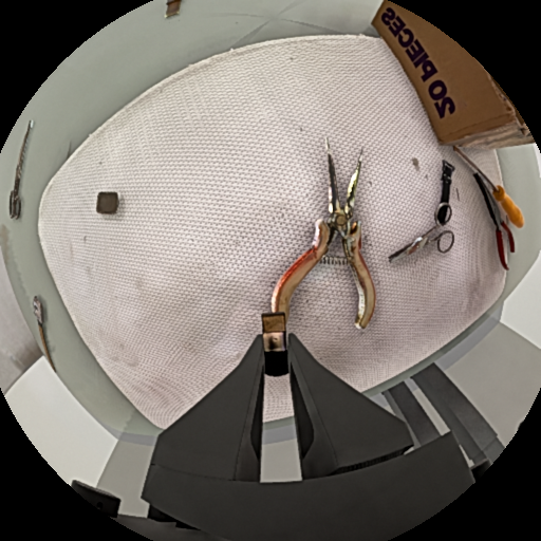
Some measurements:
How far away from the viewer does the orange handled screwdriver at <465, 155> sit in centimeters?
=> Roughly 11.1 cm.
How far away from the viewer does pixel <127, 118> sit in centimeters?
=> Roughly 10.8 cm.
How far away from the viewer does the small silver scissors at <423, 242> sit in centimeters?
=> Roughly 13.9 cm.
